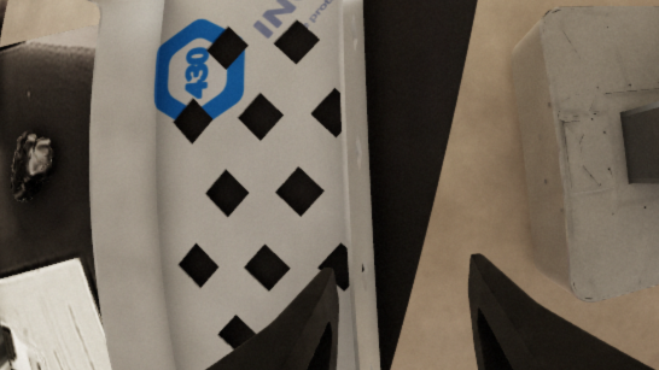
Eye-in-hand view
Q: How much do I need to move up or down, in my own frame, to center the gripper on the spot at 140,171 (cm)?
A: up by 1.1 cm
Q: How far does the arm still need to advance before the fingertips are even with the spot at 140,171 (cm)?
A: 3.8 cm
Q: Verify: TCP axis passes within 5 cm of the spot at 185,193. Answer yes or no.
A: no
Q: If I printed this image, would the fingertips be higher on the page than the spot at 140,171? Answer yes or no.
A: no
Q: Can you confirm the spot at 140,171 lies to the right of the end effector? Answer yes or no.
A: no
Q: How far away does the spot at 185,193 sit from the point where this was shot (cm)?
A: 15.3 cm
